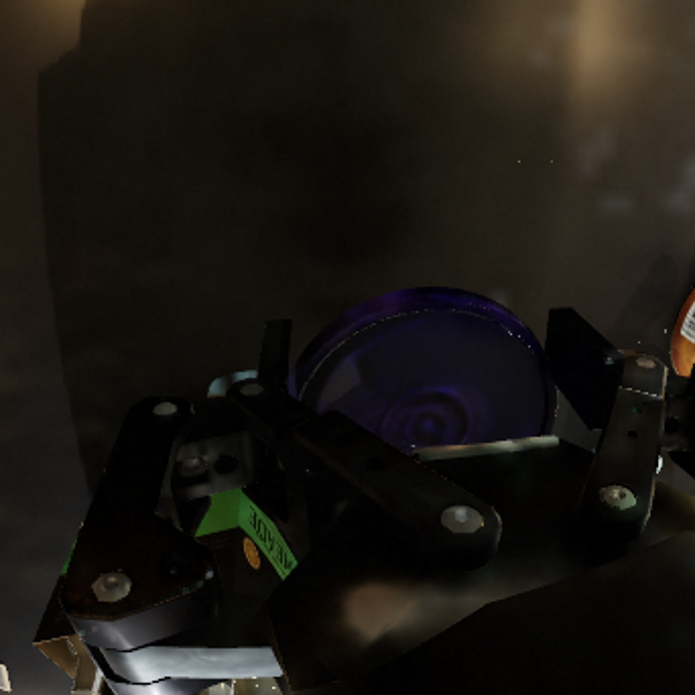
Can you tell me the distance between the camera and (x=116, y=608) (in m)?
0.064

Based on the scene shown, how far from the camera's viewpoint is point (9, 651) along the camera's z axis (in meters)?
0.384

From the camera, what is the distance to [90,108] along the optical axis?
0.211 metres

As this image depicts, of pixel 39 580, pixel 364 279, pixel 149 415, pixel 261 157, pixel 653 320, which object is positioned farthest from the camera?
pixel 39 580

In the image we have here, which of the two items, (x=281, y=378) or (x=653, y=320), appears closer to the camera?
(x=281, y=378)

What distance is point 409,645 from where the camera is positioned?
0.062 m

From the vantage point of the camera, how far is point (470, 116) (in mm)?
229

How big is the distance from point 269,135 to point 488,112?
100 mm

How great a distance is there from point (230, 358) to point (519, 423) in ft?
0.500

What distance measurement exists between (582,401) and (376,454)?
0.079 metres

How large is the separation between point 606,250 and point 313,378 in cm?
19.0

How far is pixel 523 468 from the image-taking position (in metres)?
0.094

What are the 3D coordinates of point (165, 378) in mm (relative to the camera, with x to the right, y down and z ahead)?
(-94, 17, 274)

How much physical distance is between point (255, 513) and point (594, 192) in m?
0.233

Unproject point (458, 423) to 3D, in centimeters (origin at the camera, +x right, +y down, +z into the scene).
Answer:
(3.5, 2.4, 17.1)

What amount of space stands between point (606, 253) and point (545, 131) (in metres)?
0.075

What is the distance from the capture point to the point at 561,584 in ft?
0.145

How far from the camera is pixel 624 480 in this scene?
0.259 feet

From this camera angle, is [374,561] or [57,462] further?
[57,462]

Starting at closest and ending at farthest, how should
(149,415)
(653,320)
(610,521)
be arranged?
(610,521), (149,415), (653,320)

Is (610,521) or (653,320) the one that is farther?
(653,320)

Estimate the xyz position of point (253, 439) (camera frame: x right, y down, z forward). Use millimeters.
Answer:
(-20, 20, 114)

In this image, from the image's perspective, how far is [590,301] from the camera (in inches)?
10.92
